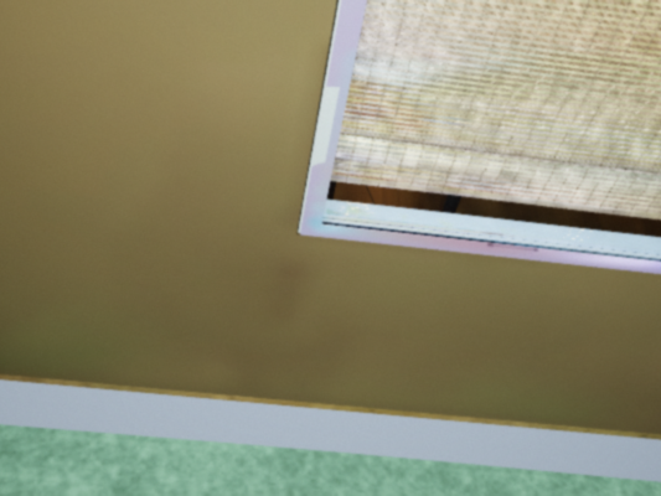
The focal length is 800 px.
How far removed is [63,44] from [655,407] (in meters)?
2.61

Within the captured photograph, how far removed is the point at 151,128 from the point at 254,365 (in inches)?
46.07

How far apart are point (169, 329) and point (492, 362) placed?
121.4cm

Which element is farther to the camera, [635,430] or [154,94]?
[635,430]

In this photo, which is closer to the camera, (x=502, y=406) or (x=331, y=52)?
(x=331, y=52)

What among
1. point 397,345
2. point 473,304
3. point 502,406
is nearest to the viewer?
point 473,304

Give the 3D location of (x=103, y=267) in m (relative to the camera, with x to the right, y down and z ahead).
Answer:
(-0.755, 0.064, 2.662)

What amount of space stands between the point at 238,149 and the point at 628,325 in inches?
60.73

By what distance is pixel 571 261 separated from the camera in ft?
8.60

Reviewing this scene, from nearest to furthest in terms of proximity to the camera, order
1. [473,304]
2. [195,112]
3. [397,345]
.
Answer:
[195,112], [473,304], [397,345]

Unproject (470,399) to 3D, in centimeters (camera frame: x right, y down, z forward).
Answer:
(56.2, 61.0, 323.8)

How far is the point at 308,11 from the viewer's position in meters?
1.96

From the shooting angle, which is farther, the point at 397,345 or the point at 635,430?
the point at 635,430

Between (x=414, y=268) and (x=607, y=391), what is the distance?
42.74 inches

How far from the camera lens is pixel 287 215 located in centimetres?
247.5

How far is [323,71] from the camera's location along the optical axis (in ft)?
6.84

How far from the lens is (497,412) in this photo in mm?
3305

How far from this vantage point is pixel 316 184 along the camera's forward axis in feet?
7.81

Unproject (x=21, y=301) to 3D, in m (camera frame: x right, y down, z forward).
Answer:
(-1.083, 0.189, 2.803)

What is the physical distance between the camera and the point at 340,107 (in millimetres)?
2171

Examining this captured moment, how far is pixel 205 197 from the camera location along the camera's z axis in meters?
2.42

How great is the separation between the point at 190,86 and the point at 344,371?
1.40 meters

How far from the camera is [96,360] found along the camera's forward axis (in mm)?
3061
